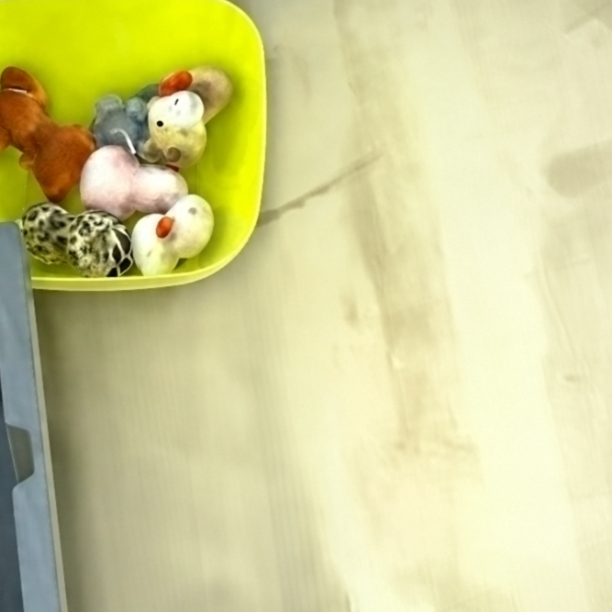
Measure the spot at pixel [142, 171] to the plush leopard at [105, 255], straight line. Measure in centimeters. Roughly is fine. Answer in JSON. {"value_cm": 6}
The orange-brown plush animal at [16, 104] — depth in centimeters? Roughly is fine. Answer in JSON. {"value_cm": 150}
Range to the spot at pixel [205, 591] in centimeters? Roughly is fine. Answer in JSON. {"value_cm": 142}
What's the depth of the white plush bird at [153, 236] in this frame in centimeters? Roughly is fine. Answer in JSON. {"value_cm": 147}
